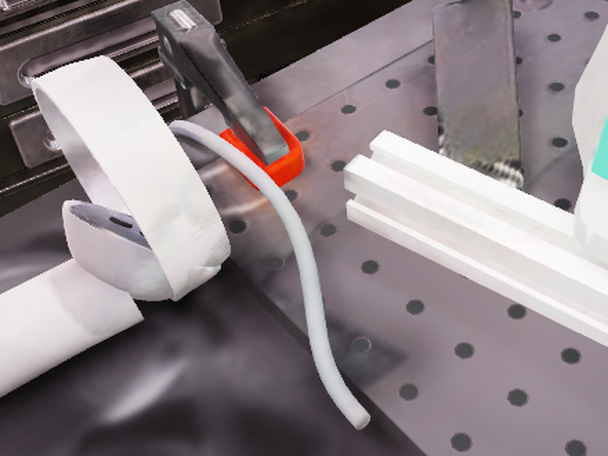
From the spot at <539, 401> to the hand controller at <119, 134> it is 16.2 cm.
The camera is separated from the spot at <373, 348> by 34.2 cm.
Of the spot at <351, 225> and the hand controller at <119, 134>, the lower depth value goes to the hand controller at <119, 134>.
